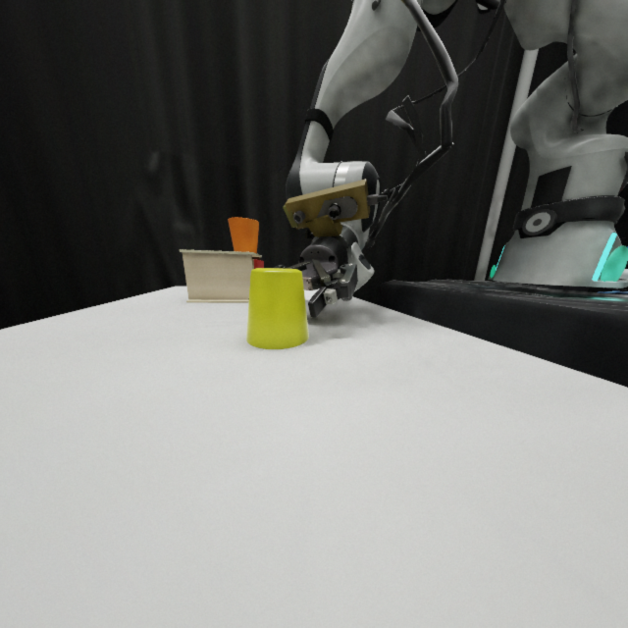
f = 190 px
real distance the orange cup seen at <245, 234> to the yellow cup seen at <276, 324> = 37.3 centimeters
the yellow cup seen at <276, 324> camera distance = 19.5 centimeters
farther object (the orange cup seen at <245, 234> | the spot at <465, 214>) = The spot at <465, 214>
